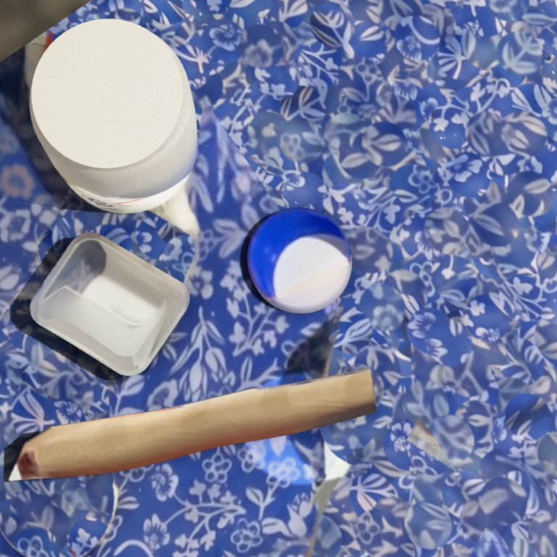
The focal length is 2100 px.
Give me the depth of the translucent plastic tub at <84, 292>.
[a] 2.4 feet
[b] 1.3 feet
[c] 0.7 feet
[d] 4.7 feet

[d] 4.7 feet

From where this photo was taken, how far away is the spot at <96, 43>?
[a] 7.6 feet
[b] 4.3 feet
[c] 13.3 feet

[b] 4.3 feet

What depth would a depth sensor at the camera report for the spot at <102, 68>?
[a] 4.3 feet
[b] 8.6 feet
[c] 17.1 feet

[a] 4.3 feet

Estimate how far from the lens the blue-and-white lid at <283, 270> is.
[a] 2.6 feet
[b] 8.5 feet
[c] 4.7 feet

[c] 4.7 feet

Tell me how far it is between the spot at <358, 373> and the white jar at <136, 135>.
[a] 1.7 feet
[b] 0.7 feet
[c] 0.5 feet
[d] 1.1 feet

[b] 0.7 feet

